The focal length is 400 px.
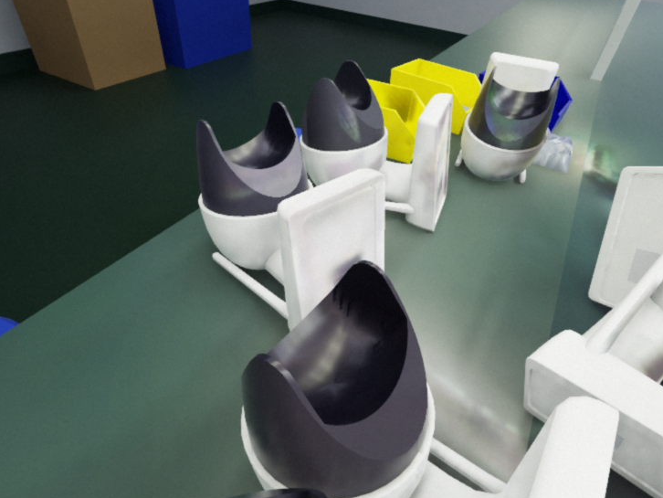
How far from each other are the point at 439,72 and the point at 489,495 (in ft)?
2.513

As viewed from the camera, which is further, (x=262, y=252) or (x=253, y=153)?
(x=253, y=153)

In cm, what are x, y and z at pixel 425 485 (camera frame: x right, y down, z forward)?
(5.5, 13.9, 23.4)

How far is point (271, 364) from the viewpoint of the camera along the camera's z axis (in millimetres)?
170

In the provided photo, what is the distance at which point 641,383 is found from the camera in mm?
230

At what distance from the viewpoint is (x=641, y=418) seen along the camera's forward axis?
0.712 feet

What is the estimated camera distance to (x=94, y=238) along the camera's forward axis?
156.5 cm

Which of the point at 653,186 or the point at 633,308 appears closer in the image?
the point at 633,308

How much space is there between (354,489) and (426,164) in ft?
1.145

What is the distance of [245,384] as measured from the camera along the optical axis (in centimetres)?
19.6

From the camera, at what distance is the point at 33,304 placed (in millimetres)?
1304

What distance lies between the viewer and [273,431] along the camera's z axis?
18.7cm

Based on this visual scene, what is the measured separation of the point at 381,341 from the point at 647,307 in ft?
0.641

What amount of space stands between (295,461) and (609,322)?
215mm

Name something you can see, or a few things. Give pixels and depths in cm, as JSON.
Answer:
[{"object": "housing", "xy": [259, 217], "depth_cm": 36.5}]

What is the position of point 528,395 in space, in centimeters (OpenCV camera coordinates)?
(15.0, 11.1, 30.3)

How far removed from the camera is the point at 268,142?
422 mm
